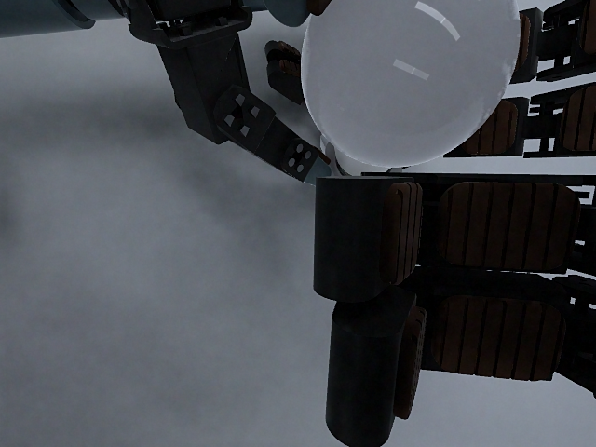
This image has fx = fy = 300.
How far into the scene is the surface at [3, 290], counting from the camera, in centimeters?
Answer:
I'd estimate 20.7cm.
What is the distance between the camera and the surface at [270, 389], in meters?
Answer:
Estimated at 0.182m.
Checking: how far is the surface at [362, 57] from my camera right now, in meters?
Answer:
I'd estimate 0.070m.
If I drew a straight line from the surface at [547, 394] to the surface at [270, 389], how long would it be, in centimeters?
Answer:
Best guess: 16.0cm.
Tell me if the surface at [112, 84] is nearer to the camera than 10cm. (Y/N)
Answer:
N
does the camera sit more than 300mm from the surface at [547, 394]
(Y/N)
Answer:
N
